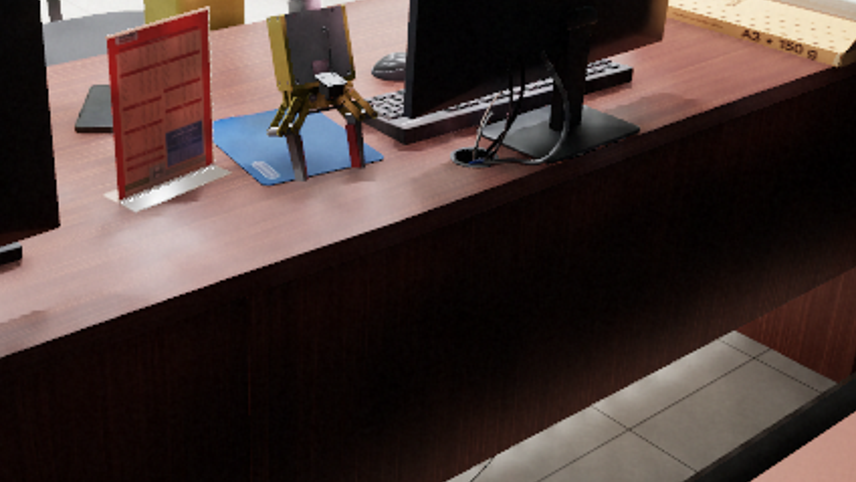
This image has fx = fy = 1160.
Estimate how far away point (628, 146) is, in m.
1.588
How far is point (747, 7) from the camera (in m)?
2.009
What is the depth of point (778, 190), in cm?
189.4
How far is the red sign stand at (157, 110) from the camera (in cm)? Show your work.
Real span ≈ 21.8 cm
Edges: (146, 24), (169, 198)
Span in pixels = √((169 - 146)² + (198 - 24)²) = 176 px
Distance = focal length × real span / span in pixels = 1160 × 21.8 / 176 = 143.7 cm
